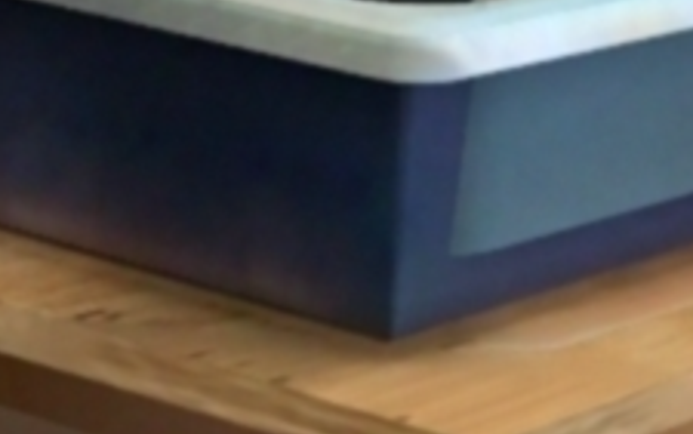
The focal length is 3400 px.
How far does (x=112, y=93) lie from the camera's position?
0.839 meters

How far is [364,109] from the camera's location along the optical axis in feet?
2.575

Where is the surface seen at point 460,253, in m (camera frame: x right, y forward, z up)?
(0.027, 0.806, -0.009)

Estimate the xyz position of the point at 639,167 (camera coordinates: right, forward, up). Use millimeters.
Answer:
(73, 850, 12)

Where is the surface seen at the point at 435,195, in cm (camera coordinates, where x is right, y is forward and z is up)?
(2.1, 79.5, 0.5)

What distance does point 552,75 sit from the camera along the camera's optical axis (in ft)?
2.673

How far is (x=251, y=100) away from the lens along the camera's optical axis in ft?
2.652

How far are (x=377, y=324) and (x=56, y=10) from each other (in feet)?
0.393

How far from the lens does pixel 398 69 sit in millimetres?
756

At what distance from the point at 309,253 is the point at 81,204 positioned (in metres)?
0.076

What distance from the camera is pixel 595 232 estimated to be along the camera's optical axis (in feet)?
2.787

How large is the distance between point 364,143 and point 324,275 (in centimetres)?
3.7

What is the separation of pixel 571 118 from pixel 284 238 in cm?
7.6

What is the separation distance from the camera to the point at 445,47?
75.7 cm

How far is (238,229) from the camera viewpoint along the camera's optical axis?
821 mm

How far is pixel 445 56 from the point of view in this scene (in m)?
0.757

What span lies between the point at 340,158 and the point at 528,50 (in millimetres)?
52
